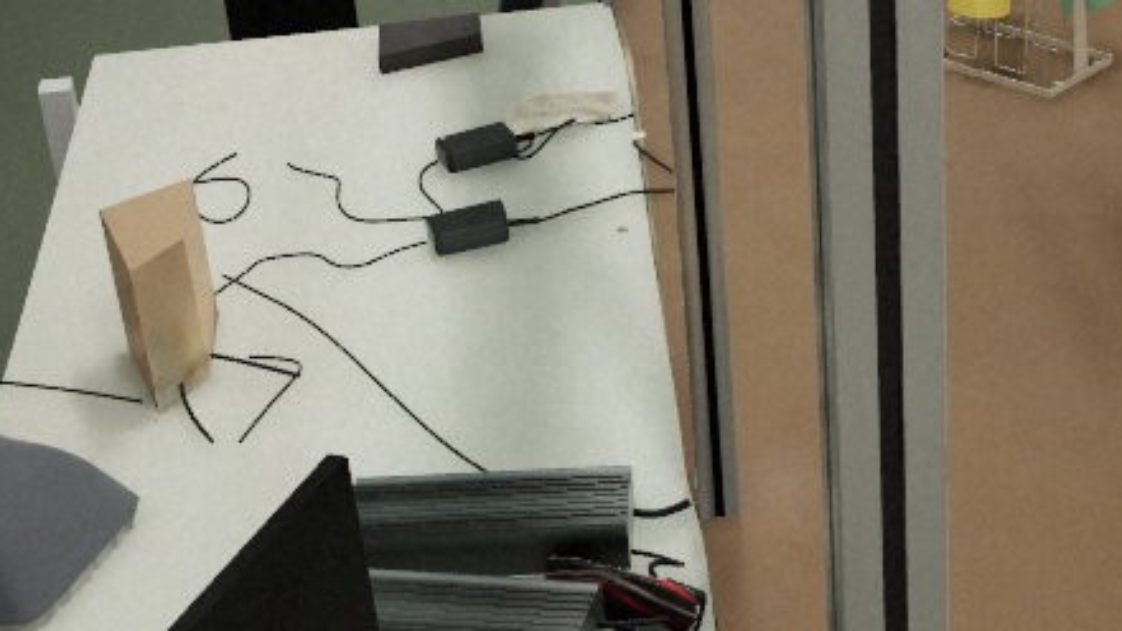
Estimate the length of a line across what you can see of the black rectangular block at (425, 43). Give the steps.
True span ≈ 12.8 cm
Edges: (379, 49), (483, 36)
Apparent span = √((483 - 379)² + (49 - 36)²) = 105 px
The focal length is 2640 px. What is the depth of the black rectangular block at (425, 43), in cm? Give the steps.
Depth = focal length · true span / apparent span = 2640 · 12.8 / 105 = 321.8 cm
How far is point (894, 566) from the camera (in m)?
0.971
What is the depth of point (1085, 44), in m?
3.057
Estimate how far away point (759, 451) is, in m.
2.429
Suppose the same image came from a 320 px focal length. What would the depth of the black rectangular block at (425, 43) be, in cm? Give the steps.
Depth = focal length · true span / apparent span = 320 · 12.8 / 105 = 39.0 cm
